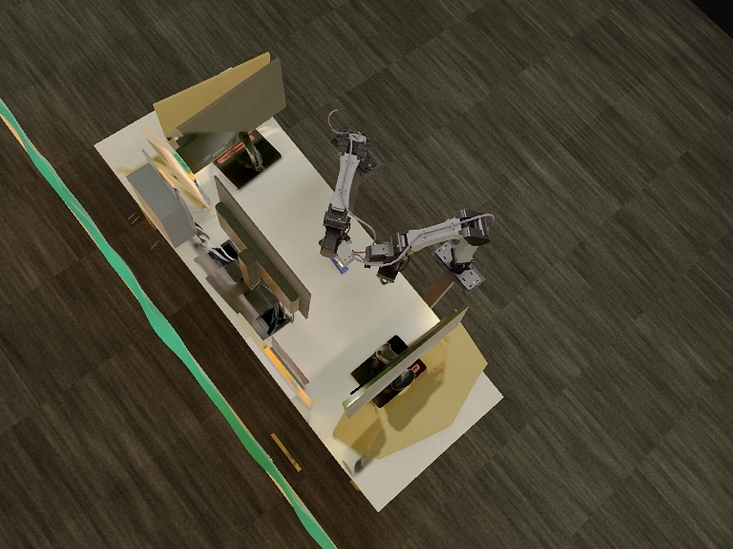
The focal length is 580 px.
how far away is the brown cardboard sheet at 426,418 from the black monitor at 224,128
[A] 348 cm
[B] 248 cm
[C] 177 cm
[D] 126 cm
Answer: D
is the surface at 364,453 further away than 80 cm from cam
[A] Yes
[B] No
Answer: A
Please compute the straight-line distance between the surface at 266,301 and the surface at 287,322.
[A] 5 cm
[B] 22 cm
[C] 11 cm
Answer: C
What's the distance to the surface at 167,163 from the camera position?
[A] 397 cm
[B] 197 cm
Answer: B
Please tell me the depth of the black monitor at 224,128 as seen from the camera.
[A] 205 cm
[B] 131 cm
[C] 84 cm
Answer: A
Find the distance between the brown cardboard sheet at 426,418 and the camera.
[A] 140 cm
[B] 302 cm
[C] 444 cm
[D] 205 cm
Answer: D
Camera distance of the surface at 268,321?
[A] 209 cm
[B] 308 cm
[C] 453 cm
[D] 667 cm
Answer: A
